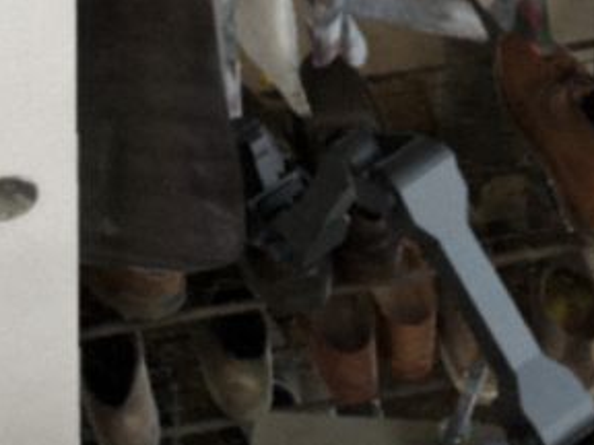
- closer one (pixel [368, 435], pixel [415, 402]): pixel [368, 435]
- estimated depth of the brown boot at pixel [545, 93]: 14.4 feet
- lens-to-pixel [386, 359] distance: 14.7 feet
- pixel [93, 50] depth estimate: 12.4 feet
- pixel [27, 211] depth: 12.5 feet
